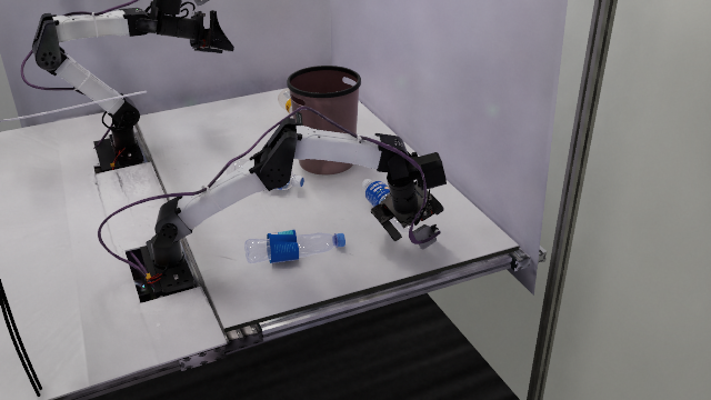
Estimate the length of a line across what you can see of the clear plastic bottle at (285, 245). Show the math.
Actual span ≈ 21.9 cm
Endpoints: (245, 252), (339, 237)
Span in the image = √((339 − 245)² + (252 − 237)²) = 95 px
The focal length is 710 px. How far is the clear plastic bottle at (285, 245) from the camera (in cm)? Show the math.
Distance = focal length × actual span ÷ span in the image = 710 × 21.9 ÷ 95 = 163.7 cm
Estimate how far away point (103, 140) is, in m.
2.115
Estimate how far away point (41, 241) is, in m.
1.680
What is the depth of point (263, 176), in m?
1.448
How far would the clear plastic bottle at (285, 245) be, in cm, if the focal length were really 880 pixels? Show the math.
Distance = focal length × actual span ÷ span in the image = 880 × 21.9 ÷ 95 = 202.9 cm
